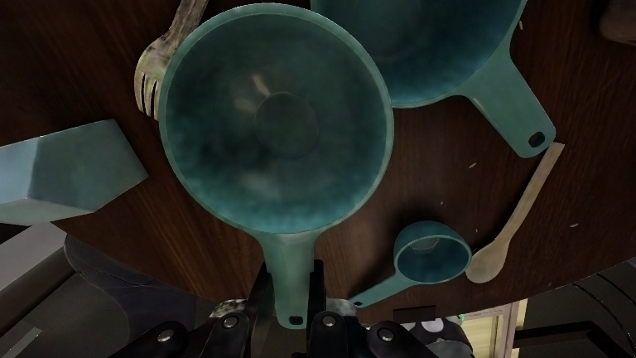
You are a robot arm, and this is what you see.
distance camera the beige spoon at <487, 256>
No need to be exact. 23 centimetres.
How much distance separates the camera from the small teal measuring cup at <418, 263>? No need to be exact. 23 centimetres.
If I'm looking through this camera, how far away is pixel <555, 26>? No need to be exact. 15 centimetres.
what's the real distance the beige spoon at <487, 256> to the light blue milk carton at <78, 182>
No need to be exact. 34 centimetres.
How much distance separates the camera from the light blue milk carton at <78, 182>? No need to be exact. 14 centimetres.
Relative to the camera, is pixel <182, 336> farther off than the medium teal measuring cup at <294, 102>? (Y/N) N.
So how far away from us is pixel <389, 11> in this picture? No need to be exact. 14 centimetres.
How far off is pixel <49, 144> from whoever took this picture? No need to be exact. 13 centimetres.
